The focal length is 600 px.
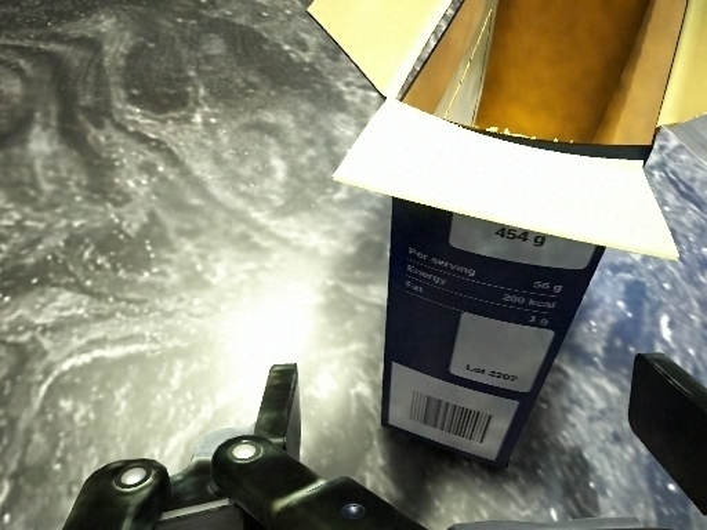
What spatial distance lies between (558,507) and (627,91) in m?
0.13

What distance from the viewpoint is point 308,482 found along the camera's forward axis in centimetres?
10.0

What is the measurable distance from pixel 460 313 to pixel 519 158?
5.2 centimetres

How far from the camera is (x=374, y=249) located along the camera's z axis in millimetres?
249

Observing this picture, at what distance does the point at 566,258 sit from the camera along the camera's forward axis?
0.11m

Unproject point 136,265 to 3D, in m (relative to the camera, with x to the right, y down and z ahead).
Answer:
(-0.087, 0.000, 0.242)

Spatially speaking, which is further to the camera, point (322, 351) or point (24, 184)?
point (24, 184)

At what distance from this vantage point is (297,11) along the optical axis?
1.233ft

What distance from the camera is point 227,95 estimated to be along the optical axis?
1.040 ft

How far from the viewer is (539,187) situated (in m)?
0.08

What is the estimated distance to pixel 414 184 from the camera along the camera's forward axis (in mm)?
74

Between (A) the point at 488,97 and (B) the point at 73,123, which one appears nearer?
(A) the point at 488,97

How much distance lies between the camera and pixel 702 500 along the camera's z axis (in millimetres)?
126

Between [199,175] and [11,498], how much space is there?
0.15m

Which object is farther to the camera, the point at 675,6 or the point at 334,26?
the point at 675,6

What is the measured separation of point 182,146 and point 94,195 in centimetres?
4.7

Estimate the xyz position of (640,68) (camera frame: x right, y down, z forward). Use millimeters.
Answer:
(79, -54, 166)

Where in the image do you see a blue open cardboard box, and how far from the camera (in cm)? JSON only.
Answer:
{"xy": [511, 162], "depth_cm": 8.9}
